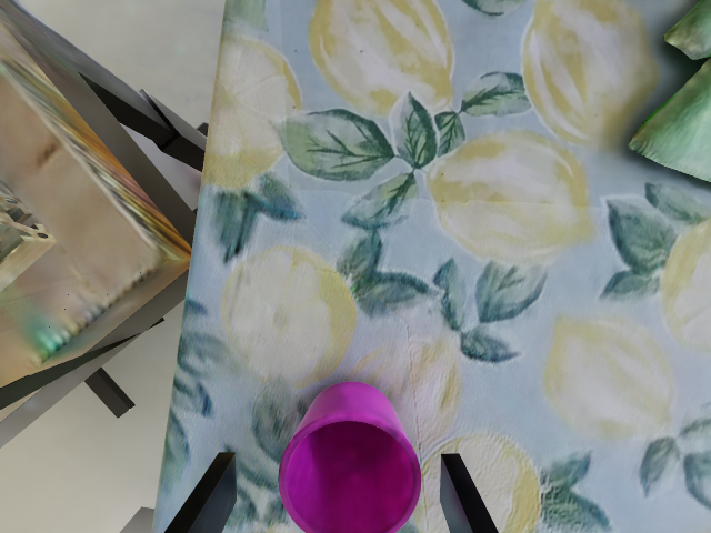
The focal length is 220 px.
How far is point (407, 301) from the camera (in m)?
0.121
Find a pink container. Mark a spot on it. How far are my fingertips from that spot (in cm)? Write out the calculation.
Where the fingertips would meet: at (340, 449), depth: about 10.0 cm
Pink container: at (371, 485), depth: about 10.9 cm
Forward = object depth - fingertip depth = 10.9 - 10.0 = 0.9 cm
Right of the fingertips: about 1.5 cm
Down from the fingertips: about 2.6 cm
Distance = sqrt(forward^2 + right^2 + down^2) = sqrt(0.9^2 + 1.5^2 + 2.6^2) = 3.1 cm
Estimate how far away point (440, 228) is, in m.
0.118
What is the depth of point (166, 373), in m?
0.927
